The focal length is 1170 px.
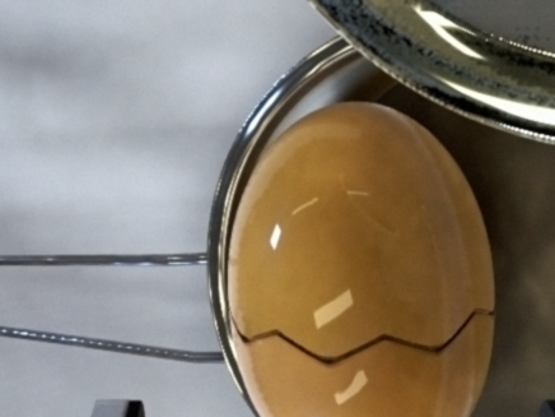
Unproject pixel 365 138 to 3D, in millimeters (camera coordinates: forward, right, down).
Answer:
(181, 14, -11)

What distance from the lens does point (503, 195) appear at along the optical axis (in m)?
0.208

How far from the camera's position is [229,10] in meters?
0.222

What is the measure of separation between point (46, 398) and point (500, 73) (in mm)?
173

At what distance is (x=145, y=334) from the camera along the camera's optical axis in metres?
0.254

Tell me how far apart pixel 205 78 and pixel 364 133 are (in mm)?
56

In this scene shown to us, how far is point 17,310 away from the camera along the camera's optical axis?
26.9 cm

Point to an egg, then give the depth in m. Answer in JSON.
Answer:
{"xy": [340, 204], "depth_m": 0.177}

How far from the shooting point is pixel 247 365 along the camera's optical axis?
19.1cm

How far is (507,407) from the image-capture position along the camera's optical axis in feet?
0.721

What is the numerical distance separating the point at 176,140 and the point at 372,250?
7.2 cm

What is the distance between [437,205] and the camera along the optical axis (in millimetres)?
180

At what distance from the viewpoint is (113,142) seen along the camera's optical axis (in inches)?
9.54

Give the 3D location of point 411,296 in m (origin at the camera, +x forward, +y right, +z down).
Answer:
(0.177, 0.020, 0.013)
